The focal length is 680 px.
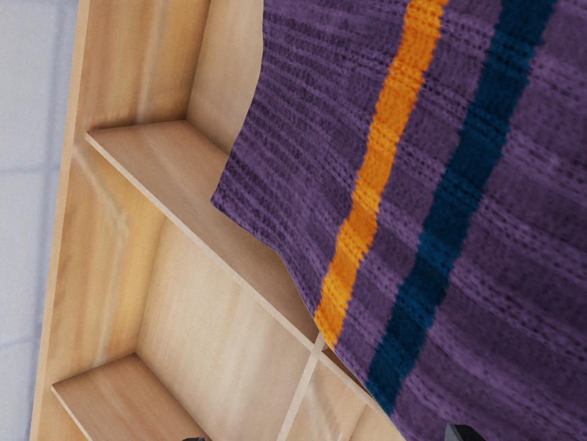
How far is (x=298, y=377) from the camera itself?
8.69 inches

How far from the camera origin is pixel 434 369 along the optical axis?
0.377 feet

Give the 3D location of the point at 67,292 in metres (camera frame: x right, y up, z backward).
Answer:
(-0.080, -0.025, -0.243)

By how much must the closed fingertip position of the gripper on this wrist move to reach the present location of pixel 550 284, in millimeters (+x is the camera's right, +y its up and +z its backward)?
(33, 25, -3)

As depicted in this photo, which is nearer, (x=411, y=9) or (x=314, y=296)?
(x=411, y=9)

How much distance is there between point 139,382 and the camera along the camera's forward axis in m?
0.28

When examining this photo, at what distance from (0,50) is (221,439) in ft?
0.51

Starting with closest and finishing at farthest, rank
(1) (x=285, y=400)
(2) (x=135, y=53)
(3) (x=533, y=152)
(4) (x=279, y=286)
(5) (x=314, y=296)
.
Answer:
(3) (x=533, y=152)
(5) (x=314, y=296)
(4) (x=279, y=286)
(2) (x=135, y=53)
(1) (x=285, y=400)

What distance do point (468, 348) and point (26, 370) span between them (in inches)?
9.16

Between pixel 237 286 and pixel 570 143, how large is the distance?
0.16m

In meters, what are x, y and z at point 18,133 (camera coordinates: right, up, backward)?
(-0.092, 0.029, -0.231)

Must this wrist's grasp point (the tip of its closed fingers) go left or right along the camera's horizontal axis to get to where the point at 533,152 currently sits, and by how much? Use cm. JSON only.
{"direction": "right", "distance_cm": 3.0}

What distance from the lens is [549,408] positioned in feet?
0.34

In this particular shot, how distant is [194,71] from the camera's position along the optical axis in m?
0.23

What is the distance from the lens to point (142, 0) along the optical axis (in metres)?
0.20

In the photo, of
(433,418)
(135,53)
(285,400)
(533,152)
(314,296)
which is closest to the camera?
(533,152)

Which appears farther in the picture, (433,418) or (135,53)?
(135,53)

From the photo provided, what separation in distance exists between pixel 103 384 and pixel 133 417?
0.065 ft

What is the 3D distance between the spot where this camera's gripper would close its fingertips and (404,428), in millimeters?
31

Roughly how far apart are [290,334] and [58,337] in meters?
0.09

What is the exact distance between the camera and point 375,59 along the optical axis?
0.12 metres

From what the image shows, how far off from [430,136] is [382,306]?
0.03 meters

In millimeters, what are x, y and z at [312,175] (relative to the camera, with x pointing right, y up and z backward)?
(4, 9, -140)

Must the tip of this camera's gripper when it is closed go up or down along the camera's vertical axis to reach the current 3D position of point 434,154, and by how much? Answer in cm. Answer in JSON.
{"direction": "up", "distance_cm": 4.5}

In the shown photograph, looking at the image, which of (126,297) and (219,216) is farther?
(126,297)

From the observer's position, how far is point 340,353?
0.14 metres

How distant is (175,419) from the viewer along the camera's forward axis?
0.874 ft
